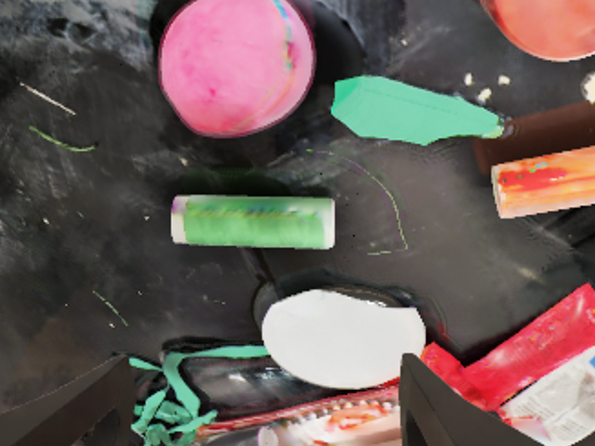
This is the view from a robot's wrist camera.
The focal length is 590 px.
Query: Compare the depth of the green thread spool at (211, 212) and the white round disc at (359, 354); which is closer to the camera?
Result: the green thread spool
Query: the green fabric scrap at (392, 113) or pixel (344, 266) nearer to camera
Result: the green fabric scrap at (392, 113)
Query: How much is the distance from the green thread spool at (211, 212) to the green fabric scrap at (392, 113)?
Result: 68mm
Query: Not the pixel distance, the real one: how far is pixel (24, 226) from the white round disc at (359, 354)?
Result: 150mm
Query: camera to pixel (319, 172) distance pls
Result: 202mm
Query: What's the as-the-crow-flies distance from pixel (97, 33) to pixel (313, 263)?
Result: 116mm
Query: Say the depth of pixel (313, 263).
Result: 226mm
